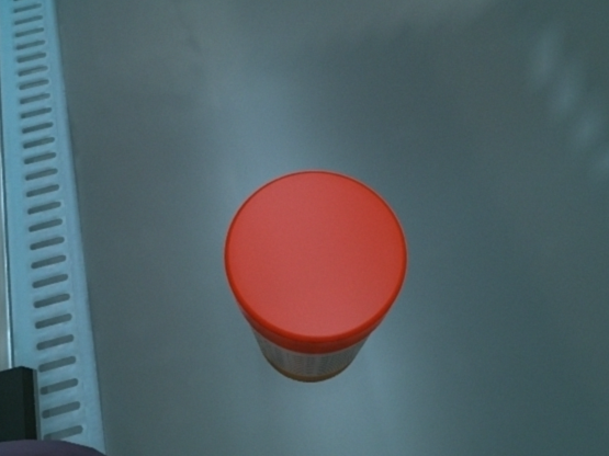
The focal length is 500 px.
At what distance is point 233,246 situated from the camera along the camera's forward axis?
0.463ft

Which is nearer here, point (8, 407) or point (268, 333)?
point (268, 333)

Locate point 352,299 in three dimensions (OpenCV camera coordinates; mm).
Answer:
(13, 19, 135)

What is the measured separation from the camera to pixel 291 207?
14.6cm

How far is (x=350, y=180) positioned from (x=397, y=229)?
0.067ft

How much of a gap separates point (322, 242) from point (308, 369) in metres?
0.068

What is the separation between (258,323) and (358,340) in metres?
0.030

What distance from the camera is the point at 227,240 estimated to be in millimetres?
142

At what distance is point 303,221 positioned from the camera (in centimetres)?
14.4

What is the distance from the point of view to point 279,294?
13.6cm

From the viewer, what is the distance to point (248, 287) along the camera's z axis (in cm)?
13.6

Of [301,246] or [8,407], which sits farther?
[8,407]

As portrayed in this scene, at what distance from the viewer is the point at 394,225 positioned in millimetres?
144

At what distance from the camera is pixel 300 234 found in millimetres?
143

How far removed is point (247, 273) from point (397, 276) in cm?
4.1

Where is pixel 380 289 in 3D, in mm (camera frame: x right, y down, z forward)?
(21, 17, 136)

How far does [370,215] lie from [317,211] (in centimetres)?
1.5

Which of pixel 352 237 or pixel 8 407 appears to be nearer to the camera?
pixel 352 237

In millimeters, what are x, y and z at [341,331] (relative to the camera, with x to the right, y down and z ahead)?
(10, 27, 132)

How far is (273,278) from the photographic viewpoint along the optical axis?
137 millimetres
